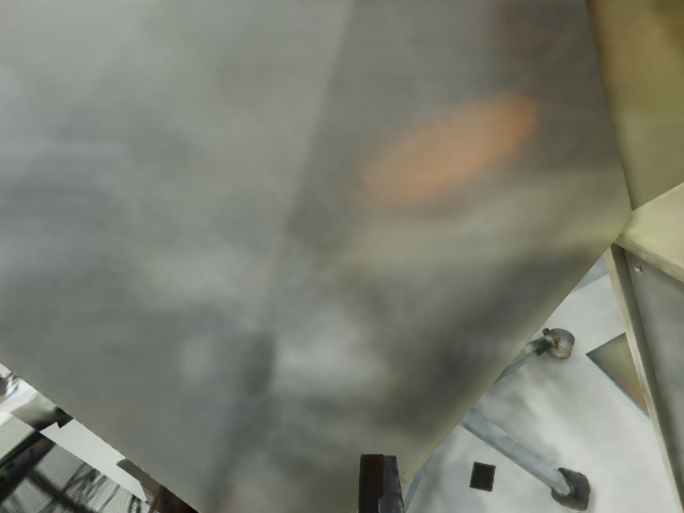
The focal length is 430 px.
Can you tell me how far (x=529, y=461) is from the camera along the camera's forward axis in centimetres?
81.0

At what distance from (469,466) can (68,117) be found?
1.07 metres

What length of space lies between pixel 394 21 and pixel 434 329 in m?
0.12

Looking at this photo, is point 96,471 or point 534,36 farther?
point 96,471

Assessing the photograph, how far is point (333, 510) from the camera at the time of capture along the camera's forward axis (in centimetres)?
17.5

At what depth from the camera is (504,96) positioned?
0.18 m

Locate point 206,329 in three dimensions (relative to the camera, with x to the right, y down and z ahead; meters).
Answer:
(-0.042, 0.023, 0.136)

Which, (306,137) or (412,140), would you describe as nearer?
(306,137)

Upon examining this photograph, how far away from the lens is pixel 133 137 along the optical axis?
0.384 ft

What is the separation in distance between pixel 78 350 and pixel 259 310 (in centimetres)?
5.0

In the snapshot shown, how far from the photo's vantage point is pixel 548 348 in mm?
1012

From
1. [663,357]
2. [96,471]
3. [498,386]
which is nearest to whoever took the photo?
[663,357]

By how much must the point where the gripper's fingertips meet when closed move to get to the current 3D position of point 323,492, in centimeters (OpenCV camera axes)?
(-1.8, 3.0, 4.8)

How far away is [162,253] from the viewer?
0.413ft

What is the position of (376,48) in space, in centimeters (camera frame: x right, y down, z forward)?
(1.2, -7.1, 14.7)

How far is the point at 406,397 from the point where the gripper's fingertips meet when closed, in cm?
6.3

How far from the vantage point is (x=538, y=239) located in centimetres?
20.8

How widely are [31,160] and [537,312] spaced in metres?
0.21

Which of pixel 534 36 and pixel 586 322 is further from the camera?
pixel 586 322

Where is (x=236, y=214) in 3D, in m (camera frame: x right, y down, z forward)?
(-0.032, -0.013, 0.134)

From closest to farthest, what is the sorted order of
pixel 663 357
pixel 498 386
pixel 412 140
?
pixel 412 140, pixel 663 357, pixel 498 386

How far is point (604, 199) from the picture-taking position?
0.754 feet

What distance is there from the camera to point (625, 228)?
0.25 m

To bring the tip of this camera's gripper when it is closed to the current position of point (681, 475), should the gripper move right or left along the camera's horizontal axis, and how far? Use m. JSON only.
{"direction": "right", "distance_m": 0.308}

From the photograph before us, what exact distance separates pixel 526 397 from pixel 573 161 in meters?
0.97

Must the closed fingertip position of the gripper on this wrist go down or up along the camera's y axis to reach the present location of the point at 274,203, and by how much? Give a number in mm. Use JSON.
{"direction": "up", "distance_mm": 80}

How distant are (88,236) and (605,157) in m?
0.24
